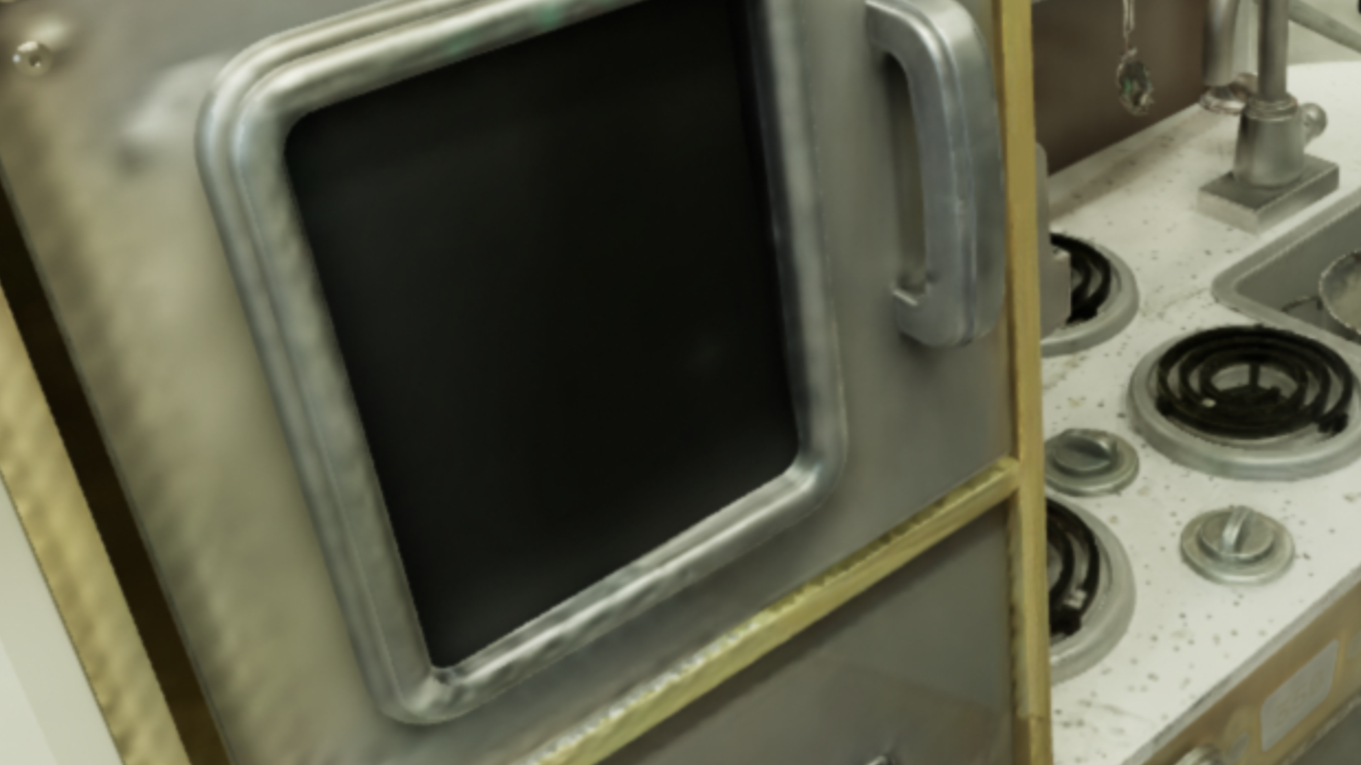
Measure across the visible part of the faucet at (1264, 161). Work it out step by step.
Actual span: about 8.9 cm
Opposite edges: (1196, 204), (1310, 133)
Apparent span = sqrt((1310 - 1196)^2 + (204 - 133)^2) = 134 px
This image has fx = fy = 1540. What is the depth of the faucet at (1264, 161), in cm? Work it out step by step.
Distance from the camera = focal length * actual span / apparent span = 1540 * 8.9 / 134 = 102.3 cm
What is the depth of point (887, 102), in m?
0.420
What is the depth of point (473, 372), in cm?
35.7
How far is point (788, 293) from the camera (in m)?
0.412
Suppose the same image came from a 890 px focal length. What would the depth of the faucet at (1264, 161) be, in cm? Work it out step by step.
Distance from the camera = focal length * actual span / apparent span = 890 * 8.9 / 134 = 59.1 cm
